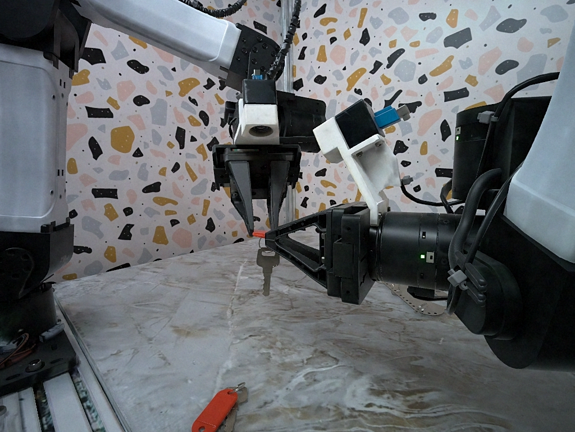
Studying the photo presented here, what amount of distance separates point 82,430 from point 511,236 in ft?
1.11

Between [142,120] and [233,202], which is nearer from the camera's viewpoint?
[233,202]

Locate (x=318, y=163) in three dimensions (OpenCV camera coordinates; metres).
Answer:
(0.104, -0.177, 1.010)

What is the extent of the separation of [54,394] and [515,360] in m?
0.38

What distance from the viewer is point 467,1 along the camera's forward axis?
0.67 m

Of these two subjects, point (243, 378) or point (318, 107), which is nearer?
point (243, 378)

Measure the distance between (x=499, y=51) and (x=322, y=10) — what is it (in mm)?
534

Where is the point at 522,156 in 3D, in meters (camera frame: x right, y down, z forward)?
(0.124, -0.032, 0.157)

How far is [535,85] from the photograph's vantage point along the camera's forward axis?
1.984 ft

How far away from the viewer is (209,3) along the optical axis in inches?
33.43

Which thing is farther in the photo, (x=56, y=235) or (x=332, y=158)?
(x=56, y=235)

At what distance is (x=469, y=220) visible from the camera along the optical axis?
16.5cm

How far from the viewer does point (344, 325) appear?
0.40 m

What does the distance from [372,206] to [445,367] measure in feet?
0.72

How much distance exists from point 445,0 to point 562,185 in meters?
0.82

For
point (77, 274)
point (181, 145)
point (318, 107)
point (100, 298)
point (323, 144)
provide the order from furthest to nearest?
point (181, 145) > point (77, 274) > point (100, 298) > point (318, 107) > point (323, 144)

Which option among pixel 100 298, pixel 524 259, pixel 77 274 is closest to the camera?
pixel 524 259

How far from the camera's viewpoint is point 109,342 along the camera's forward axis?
1.221ft

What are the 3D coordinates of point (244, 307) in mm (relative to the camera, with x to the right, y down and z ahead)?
(-67, 142, 461)

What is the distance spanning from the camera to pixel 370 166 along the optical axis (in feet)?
0.77

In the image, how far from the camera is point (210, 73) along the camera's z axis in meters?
0.40

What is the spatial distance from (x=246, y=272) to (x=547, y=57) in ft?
2.43

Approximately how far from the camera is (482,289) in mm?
125
